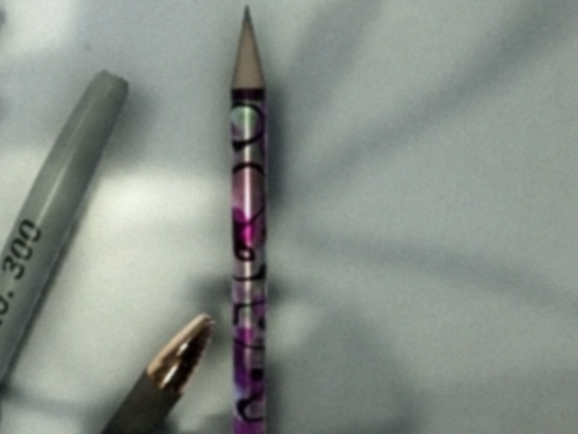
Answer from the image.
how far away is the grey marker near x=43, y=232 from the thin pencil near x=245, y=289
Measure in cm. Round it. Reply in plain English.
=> The Euclidean distance from the thin pencil near x=245, y=289 to the grey marker near x=43, y=232 measures 5 cm.
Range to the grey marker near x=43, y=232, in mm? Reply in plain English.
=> In this image, the depth of the grey marker near x=43, y=232 is roughly 104 mm.
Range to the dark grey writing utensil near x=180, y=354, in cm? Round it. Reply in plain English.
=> Relative to the camera, the dark grey writing utensil near x=180, y=354 sits at a depth of 12 cm.
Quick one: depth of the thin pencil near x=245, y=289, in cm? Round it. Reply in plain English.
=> The thin pencil near x=245, y=289 has a depth from the camera of 12 cm.
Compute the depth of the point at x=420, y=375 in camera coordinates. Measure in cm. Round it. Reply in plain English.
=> From the viewpoint of this photo, the point at x=420, y=375 is 13 cm away.
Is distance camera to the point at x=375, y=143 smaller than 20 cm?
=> yes
